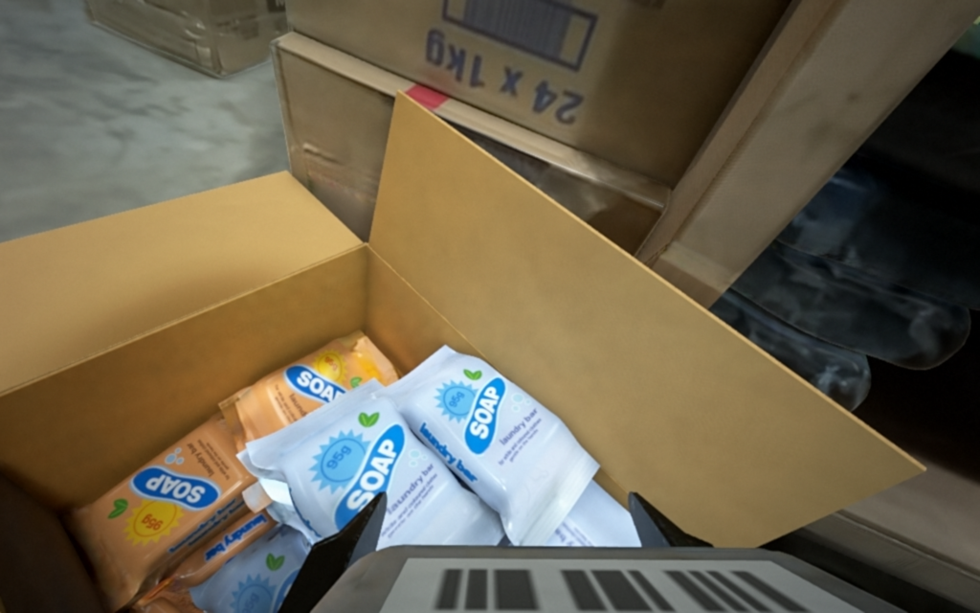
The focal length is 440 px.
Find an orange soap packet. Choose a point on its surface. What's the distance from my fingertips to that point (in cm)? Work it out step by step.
Where the fingertips would meet: pixel (507, 485), depth ≈ 16.3 cm
Orange soap packet: pixel (147, 504), depth ≈ 32.2 cm
Ahead = object depth − fingertip depth = 32.2 − 16.3 = 15.9 cm
Right of the fingertips ≈ -25.8 cm
Down from the fingertips ≈ 7.9 cm
Straight-line distance = √(ahead² + right² + down²) = √(15.9² + (-25.8)² + 7.9²) = 31.3 cm
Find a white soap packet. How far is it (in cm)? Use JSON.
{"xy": [523, 475], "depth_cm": 25.7}
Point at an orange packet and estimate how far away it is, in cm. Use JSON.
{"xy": [243, 532], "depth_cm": 36.0}
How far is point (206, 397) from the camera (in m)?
0.353
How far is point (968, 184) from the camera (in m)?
0.266
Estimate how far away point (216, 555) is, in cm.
34.7
